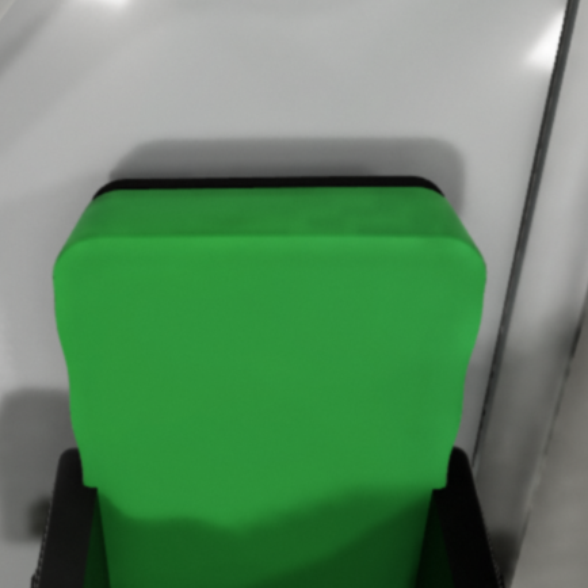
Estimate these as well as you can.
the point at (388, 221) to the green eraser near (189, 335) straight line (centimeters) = 3
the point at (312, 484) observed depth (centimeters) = 11
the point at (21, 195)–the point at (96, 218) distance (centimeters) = 3
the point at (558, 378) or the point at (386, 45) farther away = point at (558, 378)
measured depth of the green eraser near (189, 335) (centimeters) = 10
